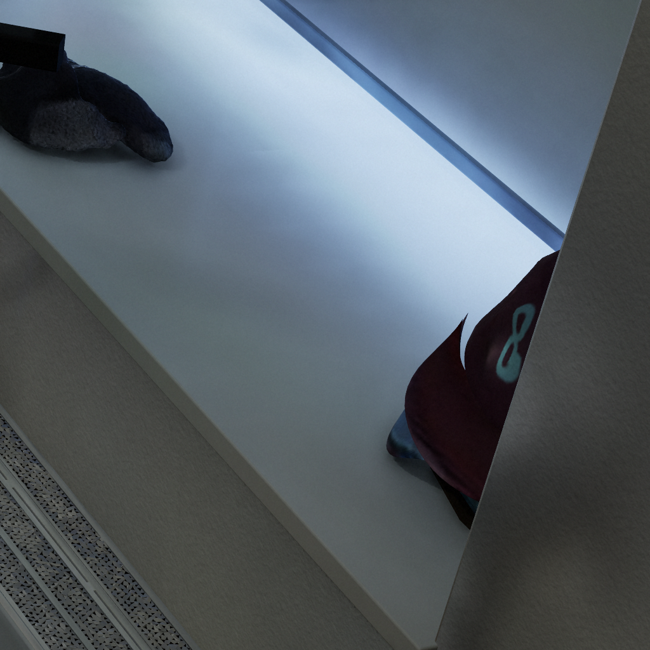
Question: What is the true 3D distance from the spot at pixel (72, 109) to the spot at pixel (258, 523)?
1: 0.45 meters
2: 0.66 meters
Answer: 1

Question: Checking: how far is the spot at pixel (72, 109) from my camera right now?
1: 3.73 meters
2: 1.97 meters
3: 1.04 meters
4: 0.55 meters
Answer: 2

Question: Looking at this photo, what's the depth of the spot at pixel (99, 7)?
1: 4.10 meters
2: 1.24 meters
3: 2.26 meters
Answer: 3

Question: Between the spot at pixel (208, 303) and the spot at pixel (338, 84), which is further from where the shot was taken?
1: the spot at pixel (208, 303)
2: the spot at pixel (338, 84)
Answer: 2

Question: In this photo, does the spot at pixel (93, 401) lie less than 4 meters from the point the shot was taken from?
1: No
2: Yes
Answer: 2

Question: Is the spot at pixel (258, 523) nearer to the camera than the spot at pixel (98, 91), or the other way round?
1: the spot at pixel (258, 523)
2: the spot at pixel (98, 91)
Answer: 1

